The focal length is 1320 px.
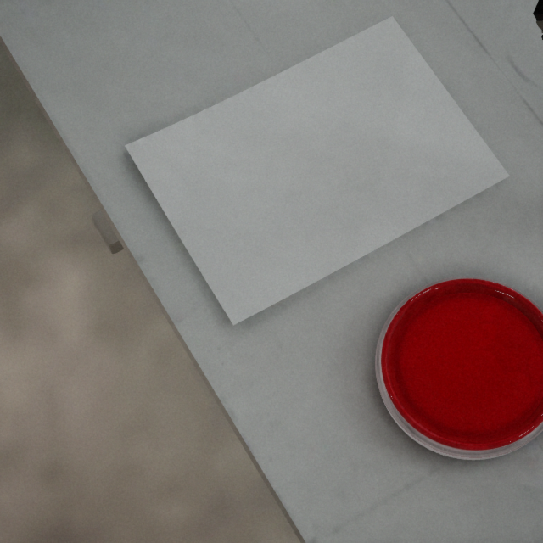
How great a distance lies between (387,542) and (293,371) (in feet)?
0.279

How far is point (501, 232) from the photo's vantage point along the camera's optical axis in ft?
1.990

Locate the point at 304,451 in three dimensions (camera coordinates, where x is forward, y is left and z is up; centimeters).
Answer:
(56.9, -1.4, -7.7)

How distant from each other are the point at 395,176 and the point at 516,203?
0.057m

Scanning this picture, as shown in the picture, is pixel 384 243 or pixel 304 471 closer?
pixel 304 471

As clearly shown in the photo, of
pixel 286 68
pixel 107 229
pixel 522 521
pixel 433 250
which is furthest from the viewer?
pixel 107 229

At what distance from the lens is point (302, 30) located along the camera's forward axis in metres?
0.652

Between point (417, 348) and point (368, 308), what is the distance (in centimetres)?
3.4

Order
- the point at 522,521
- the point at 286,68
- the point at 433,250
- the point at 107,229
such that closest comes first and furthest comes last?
the point at 522,521, the point at 433,250, the point at 286,68, the point at 107,229

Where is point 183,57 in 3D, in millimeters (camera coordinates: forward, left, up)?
(648, 43, 105)

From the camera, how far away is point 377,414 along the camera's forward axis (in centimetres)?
57.4

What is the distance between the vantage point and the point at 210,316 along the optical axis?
0.594 m

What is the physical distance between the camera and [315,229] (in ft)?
1.994

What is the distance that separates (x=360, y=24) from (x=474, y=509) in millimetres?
245

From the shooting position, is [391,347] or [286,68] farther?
[286,68]

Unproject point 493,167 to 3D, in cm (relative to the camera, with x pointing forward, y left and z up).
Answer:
(61.8, -10.4, 4.9)

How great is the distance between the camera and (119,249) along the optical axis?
1.246 meters

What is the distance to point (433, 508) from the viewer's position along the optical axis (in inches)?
21.94

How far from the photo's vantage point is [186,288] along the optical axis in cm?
60.0

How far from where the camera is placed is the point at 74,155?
628 mm

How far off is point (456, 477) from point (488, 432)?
24 millimetres

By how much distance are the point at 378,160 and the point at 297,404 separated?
0.125m
